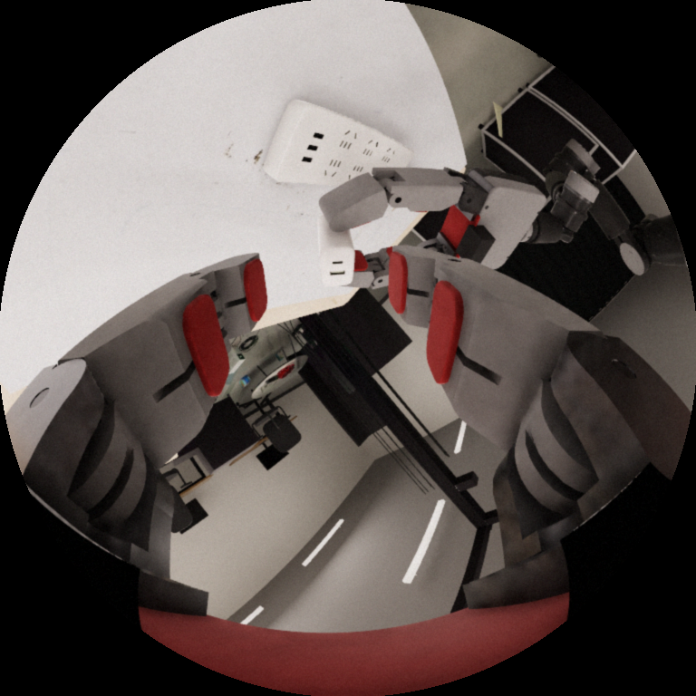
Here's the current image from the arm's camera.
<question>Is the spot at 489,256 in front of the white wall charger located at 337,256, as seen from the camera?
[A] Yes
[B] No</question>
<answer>B</answer>
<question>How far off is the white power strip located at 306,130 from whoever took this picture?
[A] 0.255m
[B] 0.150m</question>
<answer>B</answer>
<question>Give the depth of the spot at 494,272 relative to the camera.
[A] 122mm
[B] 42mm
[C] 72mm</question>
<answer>C</answer>
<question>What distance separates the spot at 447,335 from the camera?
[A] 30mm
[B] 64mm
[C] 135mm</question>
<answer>B</answer>
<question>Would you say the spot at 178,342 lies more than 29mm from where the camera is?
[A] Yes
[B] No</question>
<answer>A</answer>
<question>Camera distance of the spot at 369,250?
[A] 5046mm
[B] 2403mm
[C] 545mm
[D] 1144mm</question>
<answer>C</answer>
